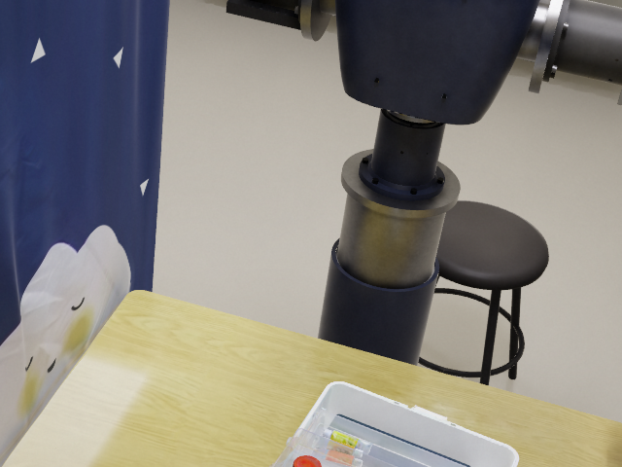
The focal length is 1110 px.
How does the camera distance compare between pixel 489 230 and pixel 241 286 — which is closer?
pixel 489 230

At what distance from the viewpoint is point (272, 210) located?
132.11 inches

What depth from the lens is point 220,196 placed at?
11.113 ft

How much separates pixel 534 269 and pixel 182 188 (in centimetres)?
132.3

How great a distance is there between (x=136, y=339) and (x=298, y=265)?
1519mm

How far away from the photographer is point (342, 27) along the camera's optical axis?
5.075 ft

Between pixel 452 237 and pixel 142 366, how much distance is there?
3.537 feet

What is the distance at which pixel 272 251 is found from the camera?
3.17 meters

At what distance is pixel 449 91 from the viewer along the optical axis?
1.53 metres

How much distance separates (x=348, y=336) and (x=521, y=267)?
74.7 centimetres

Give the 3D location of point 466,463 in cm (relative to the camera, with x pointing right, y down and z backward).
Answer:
(20.7, 30.7, -148.0)

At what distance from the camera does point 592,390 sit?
9.299 feet

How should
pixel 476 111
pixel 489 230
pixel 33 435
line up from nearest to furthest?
pixel 33 435
pixel 476 111
pixel 489 230

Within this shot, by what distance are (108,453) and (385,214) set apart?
1.791 ft

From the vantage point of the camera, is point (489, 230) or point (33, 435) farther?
point (489, 230)

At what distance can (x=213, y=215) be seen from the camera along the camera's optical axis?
3.29 metres

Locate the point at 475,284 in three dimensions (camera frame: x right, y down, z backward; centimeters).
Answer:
(35.7, 11.1, -240.1)

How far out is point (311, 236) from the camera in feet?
10.70

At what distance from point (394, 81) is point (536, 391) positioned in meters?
1.47

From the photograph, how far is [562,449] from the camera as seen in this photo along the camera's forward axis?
1.55m

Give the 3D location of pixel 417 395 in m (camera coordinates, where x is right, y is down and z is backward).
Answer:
(0.154, 0.235, -1.607)

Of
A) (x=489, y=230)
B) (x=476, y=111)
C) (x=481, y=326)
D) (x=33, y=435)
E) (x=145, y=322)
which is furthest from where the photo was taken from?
(x=481, y=326)

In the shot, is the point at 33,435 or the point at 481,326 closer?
the point at 33,435
